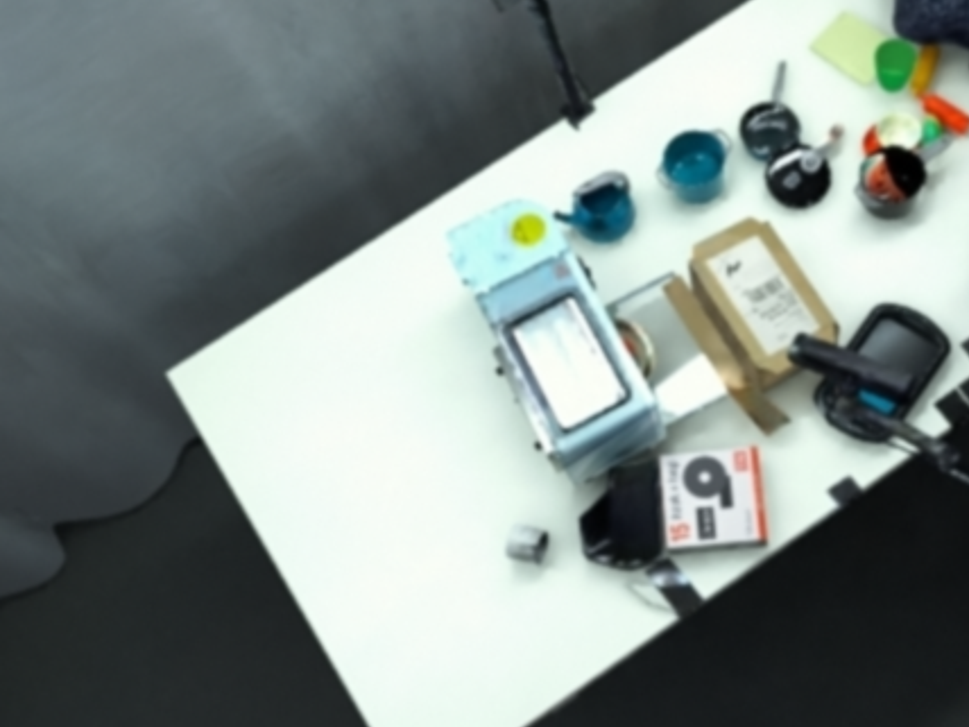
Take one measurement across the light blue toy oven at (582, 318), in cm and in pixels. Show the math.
Physical span ≈ 47.6 cm
Edges: (521, 199), (651, 450)
Apparent span = √((651 - 521)² + (450 - 199)²) = 283 px
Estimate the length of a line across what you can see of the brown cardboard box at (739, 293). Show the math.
Physical span ≈ 27.8 cm
Edges: (703, 240), (794, 374)
Apparent span = √((794 - 703)² + (374 - 240)²) = 162 px
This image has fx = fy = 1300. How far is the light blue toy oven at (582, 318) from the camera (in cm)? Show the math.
Distance from the camera = focal length · physical span / apparent span = 1300 · 47.6 / 283 = 218.7 cm
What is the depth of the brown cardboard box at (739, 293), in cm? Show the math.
Distance from the camera = focal length · physical span / apparent span = 1300 · 27.8 / 162 = 223.1 cm
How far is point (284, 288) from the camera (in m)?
2.832
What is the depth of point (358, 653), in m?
2.166
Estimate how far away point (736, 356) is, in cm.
225.8
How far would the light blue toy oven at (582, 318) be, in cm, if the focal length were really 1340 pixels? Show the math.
Distance from the camera = focal length · physical span / apparent span = 1340 · 47.6 / 283 = 225.4 cm
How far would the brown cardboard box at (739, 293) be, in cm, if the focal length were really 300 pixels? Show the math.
Distance from the camera = focal length · physical span / apparent span = 300 · 27.8 / 162 = 51.5 cm
